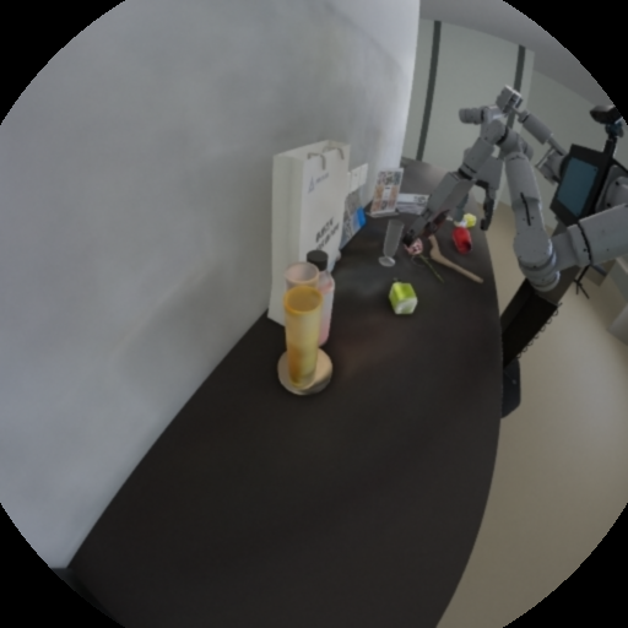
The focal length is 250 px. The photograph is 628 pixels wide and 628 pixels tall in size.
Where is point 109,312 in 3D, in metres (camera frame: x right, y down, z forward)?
(-0.243, -0.002, 0.232)

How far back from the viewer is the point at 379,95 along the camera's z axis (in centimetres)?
69.5

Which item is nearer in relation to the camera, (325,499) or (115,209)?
(115,209)

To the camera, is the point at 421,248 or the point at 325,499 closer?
the point at 325,499

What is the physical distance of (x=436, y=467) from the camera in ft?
1.174

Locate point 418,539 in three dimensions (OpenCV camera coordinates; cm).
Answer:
(17.1, 36.8, 27.0)

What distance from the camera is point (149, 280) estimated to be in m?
0.275

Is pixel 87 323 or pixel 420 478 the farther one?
pixel 420 478

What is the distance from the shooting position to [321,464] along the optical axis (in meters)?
0.370

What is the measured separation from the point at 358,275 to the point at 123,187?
621 millimetres

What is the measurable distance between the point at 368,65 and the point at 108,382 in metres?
1.031

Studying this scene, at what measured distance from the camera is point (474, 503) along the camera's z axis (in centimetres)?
30.0

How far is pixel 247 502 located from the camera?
0.316 metres

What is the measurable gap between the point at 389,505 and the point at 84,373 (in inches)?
18.99

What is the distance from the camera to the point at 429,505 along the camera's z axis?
0.310 metres

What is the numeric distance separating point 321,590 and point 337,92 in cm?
100.9

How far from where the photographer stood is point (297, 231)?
0.392 metres
